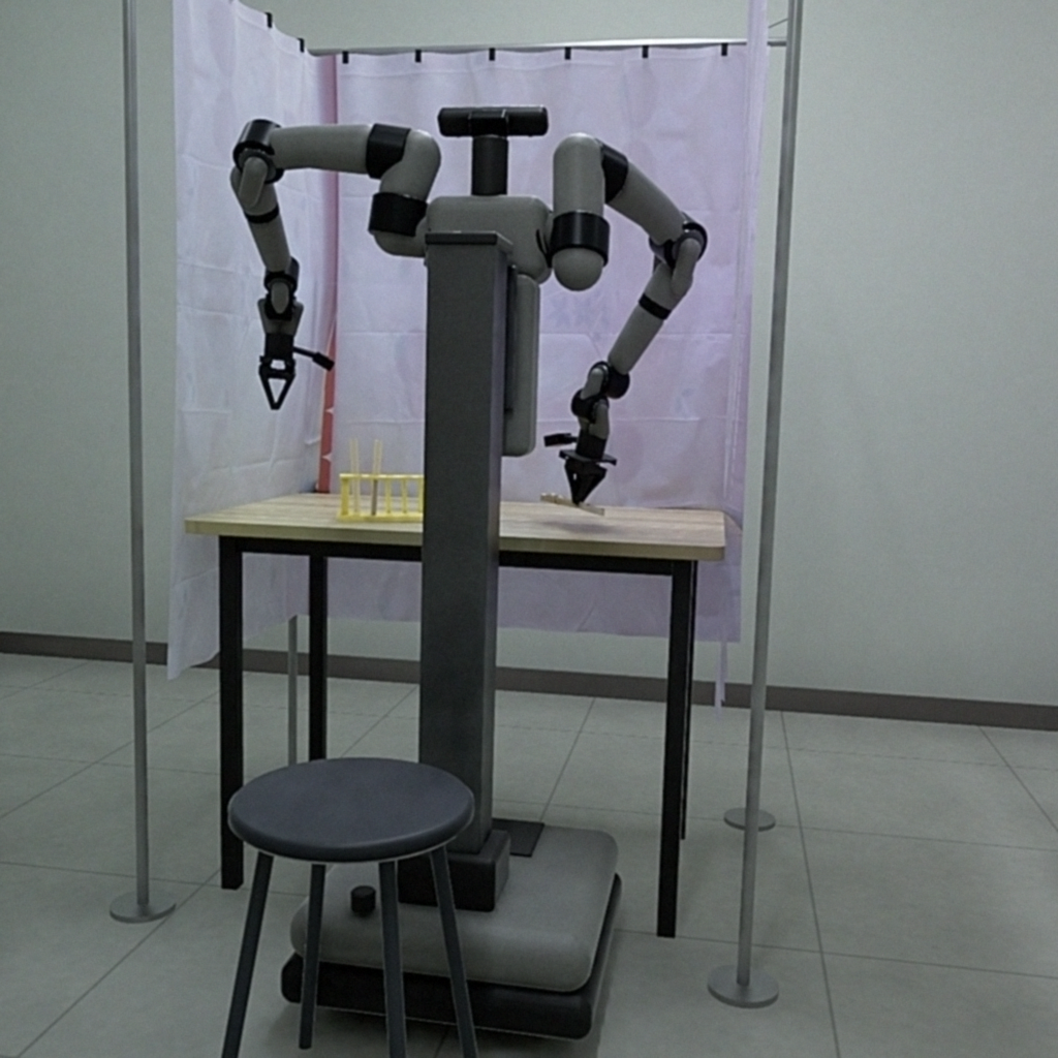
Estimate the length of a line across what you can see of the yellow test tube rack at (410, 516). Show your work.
Actual size ≈ 8.7 cm
Edge pixels: (379, 520), (380, 475)
Apparent size = √((380 − 379)² + (520 − 475)²) = 45 px
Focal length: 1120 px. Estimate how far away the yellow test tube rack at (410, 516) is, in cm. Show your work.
Depth = focal length × actual size / apparent size = 1120 × 8.7 / 45 = 216.5 cm
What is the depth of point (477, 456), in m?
1.659
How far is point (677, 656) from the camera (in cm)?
199.6
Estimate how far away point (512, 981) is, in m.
1.663
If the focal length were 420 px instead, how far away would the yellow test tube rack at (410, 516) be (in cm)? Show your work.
Depth = focal length × actual size / apparent size = 420 × 8.7 / 45 = 81.2 cm
